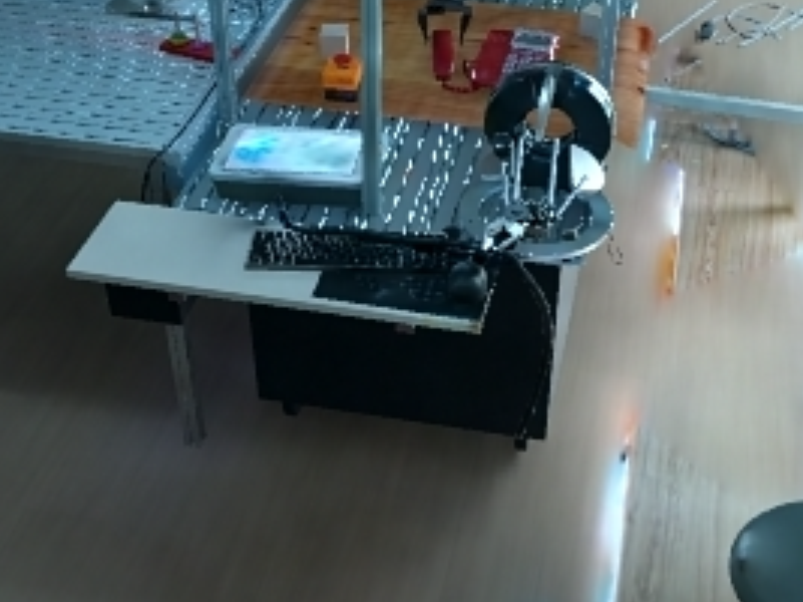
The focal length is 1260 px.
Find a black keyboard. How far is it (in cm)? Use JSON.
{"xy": [380, 257], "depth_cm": 226.0}
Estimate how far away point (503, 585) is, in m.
2.664
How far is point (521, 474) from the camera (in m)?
2.916
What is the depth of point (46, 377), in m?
3.158
